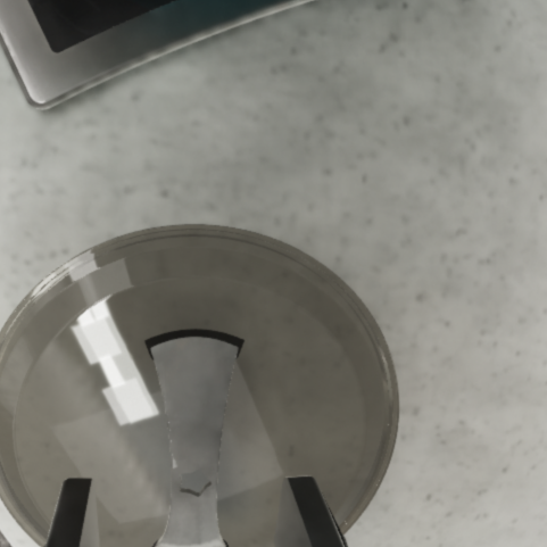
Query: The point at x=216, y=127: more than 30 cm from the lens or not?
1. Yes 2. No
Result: 2.
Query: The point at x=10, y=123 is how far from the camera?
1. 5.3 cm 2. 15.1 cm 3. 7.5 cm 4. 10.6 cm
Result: 4.
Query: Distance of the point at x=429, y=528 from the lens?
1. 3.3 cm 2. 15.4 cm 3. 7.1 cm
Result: 2.
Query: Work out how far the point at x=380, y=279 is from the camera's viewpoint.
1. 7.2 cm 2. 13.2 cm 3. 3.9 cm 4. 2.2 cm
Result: 2.
